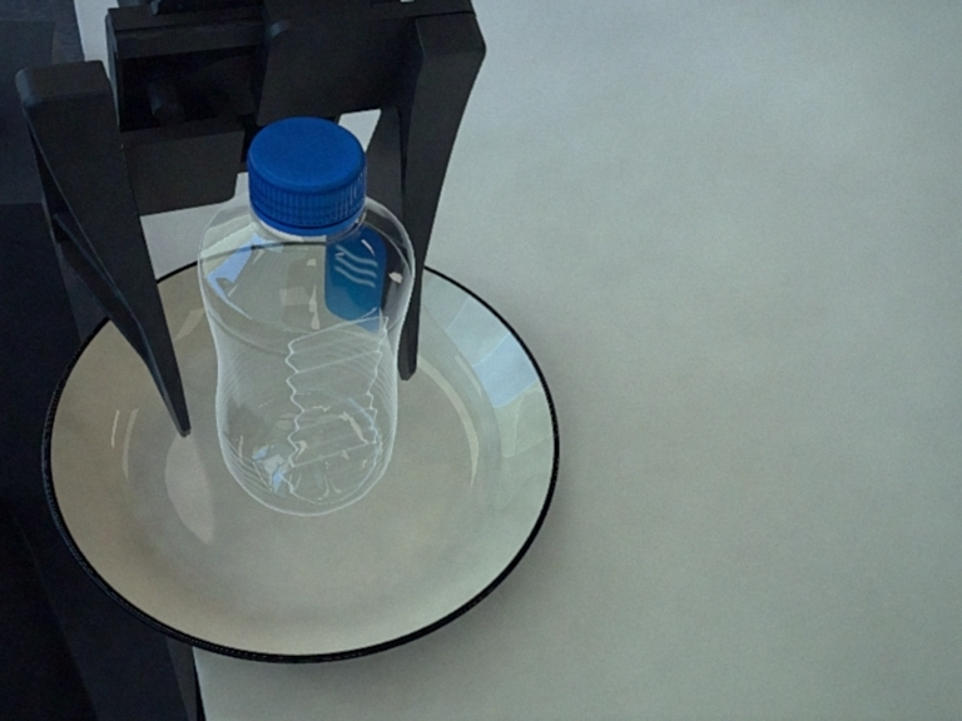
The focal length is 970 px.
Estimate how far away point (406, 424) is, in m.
0.388
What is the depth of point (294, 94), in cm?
29.2
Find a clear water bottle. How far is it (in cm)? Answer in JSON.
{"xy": [274, 308], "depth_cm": 26.9}
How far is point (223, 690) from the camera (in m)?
0.322
